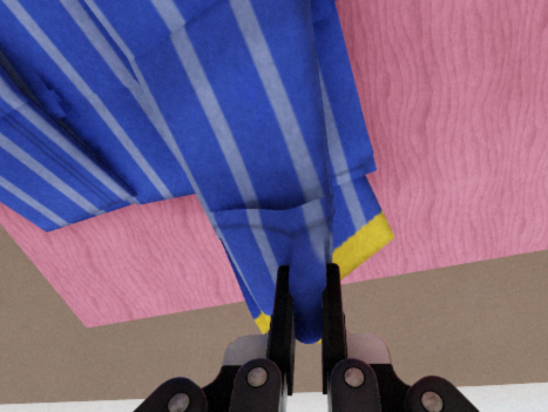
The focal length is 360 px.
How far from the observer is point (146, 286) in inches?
11.29

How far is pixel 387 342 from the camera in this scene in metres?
0.448

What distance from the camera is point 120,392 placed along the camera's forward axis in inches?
21.80

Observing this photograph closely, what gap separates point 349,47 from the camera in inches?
7.15

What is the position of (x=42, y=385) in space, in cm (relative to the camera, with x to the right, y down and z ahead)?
(-31.5, 25.8, 56.3)

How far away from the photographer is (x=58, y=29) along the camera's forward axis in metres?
0.169

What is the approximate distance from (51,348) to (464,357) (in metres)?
0.548

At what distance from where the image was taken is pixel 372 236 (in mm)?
181

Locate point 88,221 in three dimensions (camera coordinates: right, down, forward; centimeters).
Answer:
(-11.7, 1.1, 26.0)

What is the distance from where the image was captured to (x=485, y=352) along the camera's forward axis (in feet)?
1.433

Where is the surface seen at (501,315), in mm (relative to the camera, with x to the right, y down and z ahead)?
(288, 134, 404)

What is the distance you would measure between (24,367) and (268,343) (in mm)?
581

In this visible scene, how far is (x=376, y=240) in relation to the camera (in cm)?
18.1

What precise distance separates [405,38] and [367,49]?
0.019 metres

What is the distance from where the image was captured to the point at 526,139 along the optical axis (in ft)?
0.628
